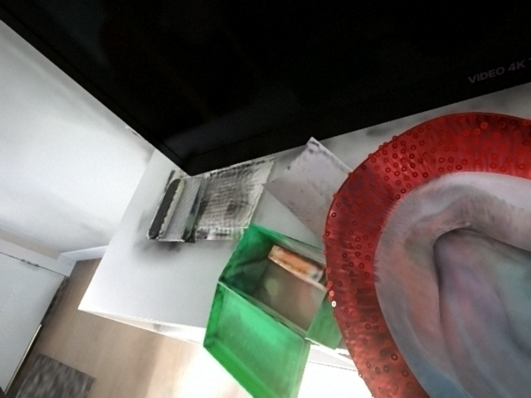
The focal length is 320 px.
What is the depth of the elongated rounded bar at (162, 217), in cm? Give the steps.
True size: about 13.2 cm
Edges: (153, 240), (179, 179)
Size in the image = sqrt((179 - 153)^2 + (240 - 179)^2) = 66 px
Depth = focal length * true size / size in the image = 320 * 13.2 / 66 = 64.0 cm
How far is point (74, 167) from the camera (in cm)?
112.6
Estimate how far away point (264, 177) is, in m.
0.525
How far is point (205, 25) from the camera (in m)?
0.331
